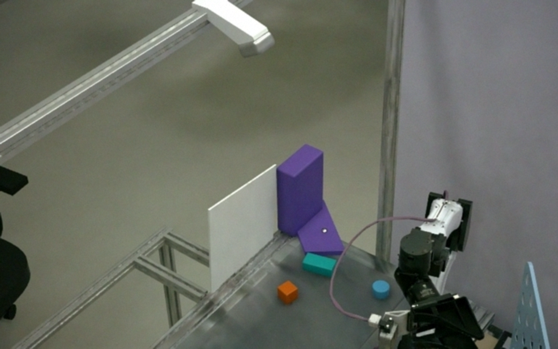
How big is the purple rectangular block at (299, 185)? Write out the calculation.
True size ≈ 21.5 cm
Endpoints: (299, 149), (299, 229)
Apparent size = 229 - 149 = 80 px
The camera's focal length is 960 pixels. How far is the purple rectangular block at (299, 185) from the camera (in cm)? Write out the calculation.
Depth = focal length · true size / apparent size = 960 · 21.5 / 80 = 258.0 cm
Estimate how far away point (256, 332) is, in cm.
227.4
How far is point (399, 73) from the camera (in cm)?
214.2
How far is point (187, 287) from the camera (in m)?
2.399
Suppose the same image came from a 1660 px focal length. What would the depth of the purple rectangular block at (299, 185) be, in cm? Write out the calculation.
Depth = focal length · true size / apparent size = 1660 · 21.5 / 80 = 446.1 cm
